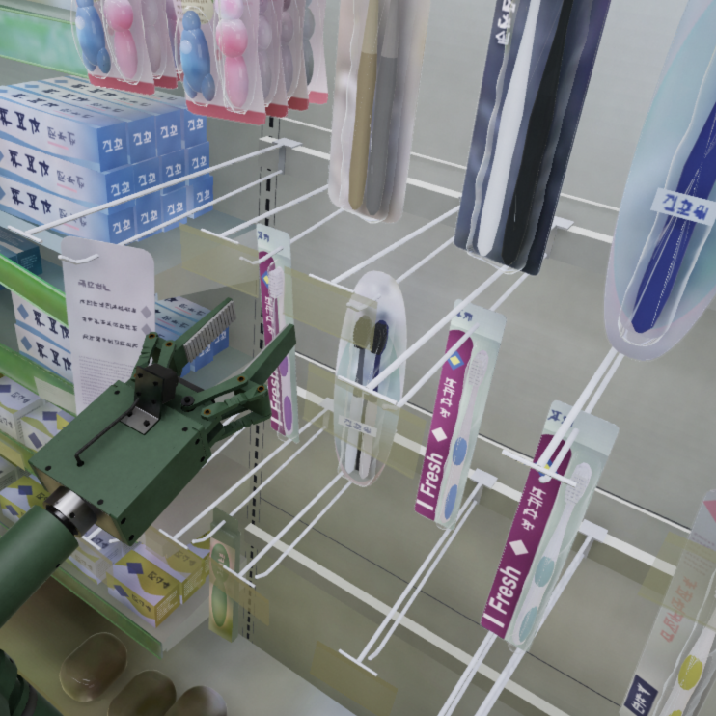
Looking through the camera, the point at [22, 590] is about 44.4 cm away.
The range from the camera to the dark rounded block at pixel [95, 663] is 118.5 cm.
For the clear pack at pixel [666, 661] versus the point at [613, 257], closer to the camera is the point at [613, 257].
The point at [18, 691] is at a depth of 44.6 cm.
As the crow flies, the point at [22, 590] to the clear pack at pixel [666, 661] is 42.5 cm.
Comparing the point at [563, 228] with the point at [688, 77], the object at greater depth is the point at [563, 228].
The point at [68, 544] appears at a camera distance of 46.8 cm.
